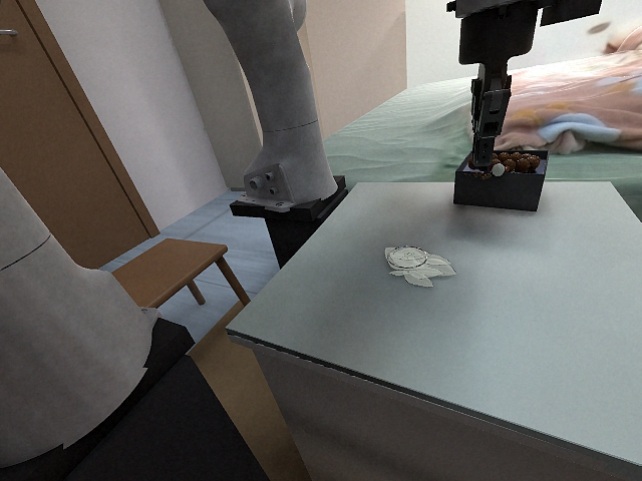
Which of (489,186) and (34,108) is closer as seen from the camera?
(489,186)

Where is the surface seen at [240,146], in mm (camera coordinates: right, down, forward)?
(-552, -641, 1924)

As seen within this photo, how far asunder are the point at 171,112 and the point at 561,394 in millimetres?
2147

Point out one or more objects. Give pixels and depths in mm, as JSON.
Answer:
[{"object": "stool", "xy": [136, 278], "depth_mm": 742}, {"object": "brown bead bracelet", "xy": [530, 164], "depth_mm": 419}]

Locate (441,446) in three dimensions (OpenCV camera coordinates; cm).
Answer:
(11.7, 19.9, 27.2)

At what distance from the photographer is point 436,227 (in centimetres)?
43.2

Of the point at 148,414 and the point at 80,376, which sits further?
the point at 148,414

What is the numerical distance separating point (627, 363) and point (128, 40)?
2.193 metres

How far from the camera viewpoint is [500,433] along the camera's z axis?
20.6cm

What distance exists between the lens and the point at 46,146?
1.258 metres

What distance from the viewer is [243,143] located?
189.9 centimetres

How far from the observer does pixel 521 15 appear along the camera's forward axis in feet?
0.947

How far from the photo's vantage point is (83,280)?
245 millimetres

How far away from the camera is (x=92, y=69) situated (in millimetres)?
1408

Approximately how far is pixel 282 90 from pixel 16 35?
1450 mm

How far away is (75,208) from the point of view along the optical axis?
1371 mm

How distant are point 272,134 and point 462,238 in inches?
14.16

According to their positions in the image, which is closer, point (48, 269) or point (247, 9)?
point (48, 269)
